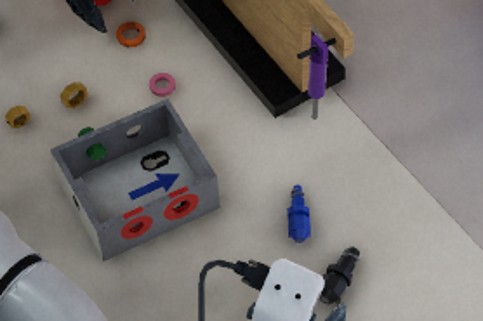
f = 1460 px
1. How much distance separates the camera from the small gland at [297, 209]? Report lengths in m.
1.44 m
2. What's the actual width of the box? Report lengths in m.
0.14 m
